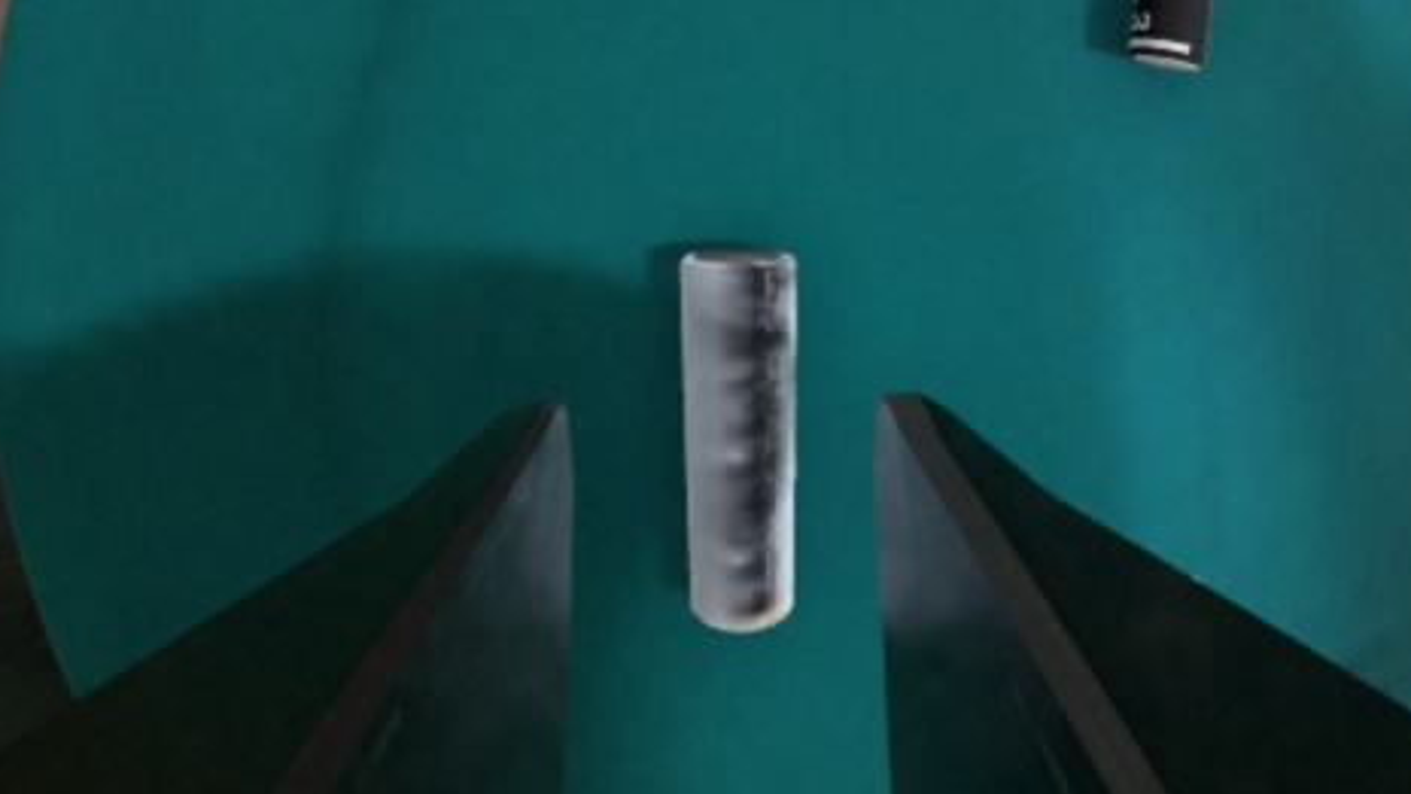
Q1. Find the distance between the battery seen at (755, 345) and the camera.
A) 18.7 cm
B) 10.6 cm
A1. B

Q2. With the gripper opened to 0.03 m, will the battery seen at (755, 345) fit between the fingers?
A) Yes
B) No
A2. A

